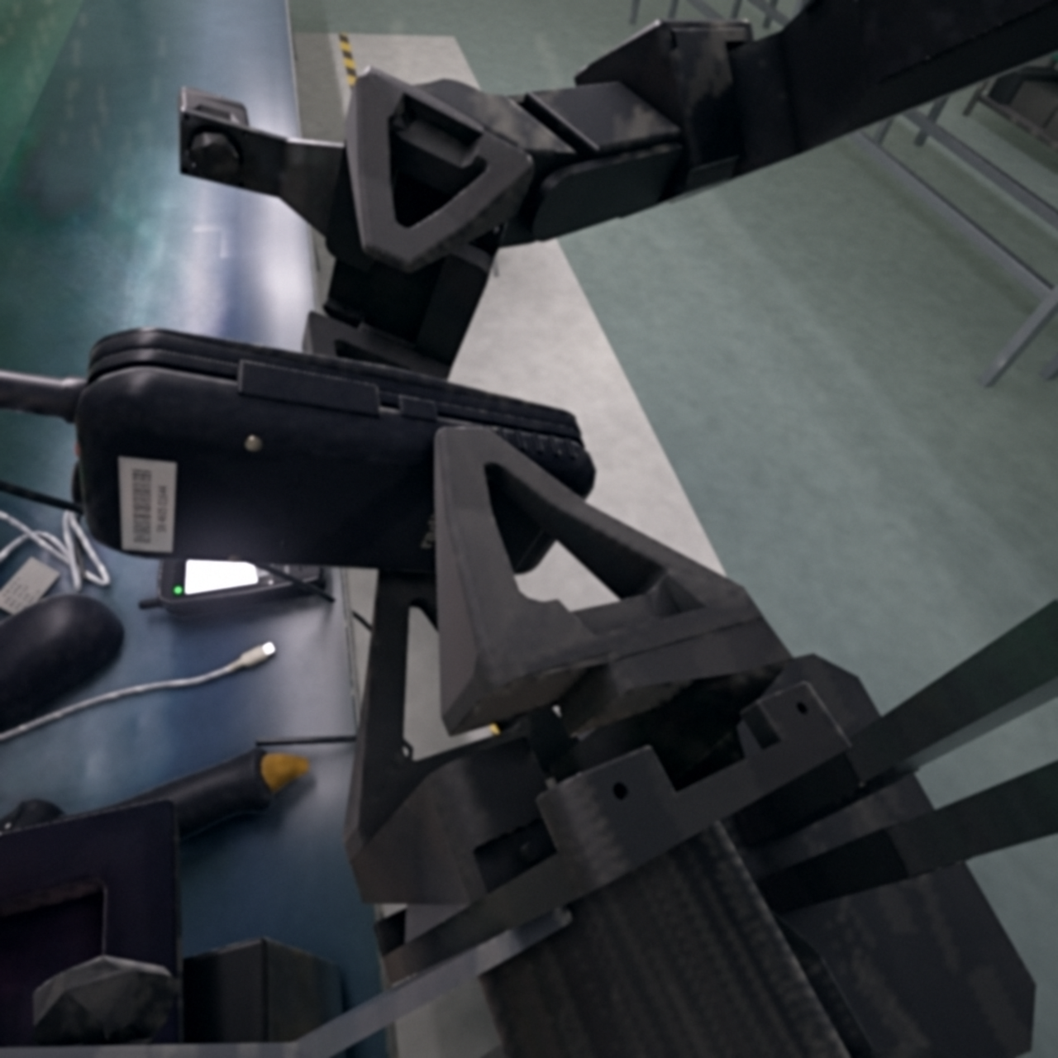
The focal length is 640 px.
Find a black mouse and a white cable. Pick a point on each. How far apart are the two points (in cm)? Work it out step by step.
Black mouse: at (69, 623), depth ≈ 46.2 cm
White cable: at (31, 725), depth ≈ 44.8 cm
Difference in the image plane ≈ 7.2 cm
Depth difference = 46.2 - 44.8 = 1.4 cm
Total distance = sqrt(difference in the image plane^2 + depth difference^2) = sqrt(7.2^2 + 1.4^2) = 7.3 cm
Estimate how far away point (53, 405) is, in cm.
12.9
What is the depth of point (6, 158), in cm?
90.7
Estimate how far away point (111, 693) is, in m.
0.466
